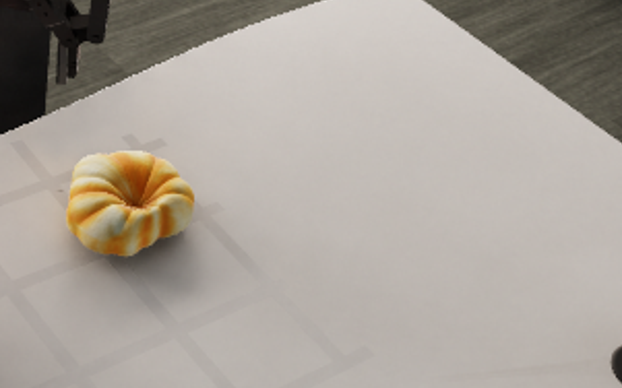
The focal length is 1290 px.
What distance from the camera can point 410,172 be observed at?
113.8cm

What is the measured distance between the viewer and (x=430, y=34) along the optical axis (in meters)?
1.315

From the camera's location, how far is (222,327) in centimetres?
95.4

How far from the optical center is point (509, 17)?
2735 mm

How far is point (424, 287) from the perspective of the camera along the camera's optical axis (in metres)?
1.030

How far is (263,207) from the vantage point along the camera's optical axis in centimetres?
106.5

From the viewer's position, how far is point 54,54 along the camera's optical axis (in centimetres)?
234.0

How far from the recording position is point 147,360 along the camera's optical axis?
915 millimetres

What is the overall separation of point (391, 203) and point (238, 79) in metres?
0.200

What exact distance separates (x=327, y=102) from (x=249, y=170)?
13.4 cm

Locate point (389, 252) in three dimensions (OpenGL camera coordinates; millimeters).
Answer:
(63, -48, -1053)

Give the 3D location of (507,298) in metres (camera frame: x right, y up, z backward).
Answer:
(0.154, -0.082, -1.040)

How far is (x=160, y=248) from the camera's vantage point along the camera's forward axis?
1.004 meters

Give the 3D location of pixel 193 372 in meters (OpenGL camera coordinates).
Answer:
(-0.084, -0.128, -0.915)

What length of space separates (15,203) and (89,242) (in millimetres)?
86

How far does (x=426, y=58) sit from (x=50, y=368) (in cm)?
55.0

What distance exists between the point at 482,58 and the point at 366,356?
0.440m

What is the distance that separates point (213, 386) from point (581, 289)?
1.082 feet
